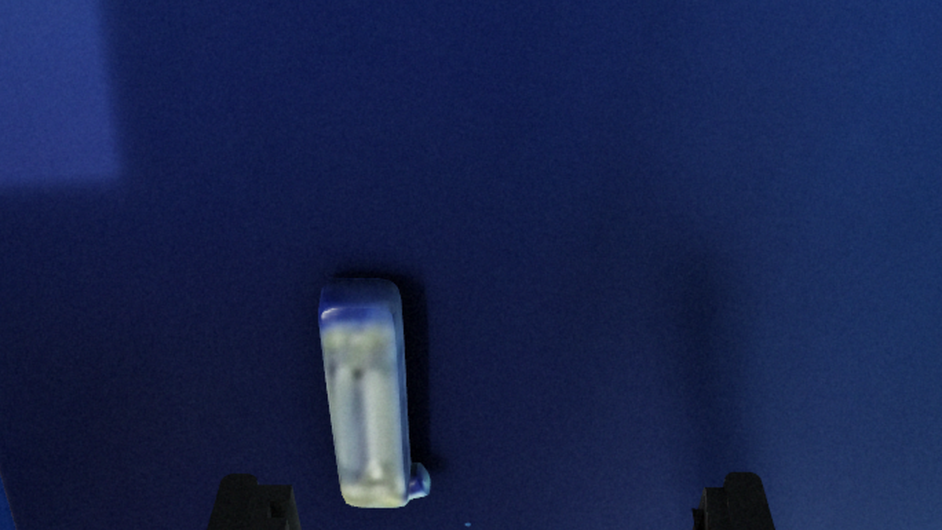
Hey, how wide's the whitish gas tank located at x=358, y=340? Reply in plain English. 1.5 centimeters or so.
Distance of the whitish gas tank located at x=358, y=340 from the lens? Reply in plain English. Looks like 20.7 centimeters.
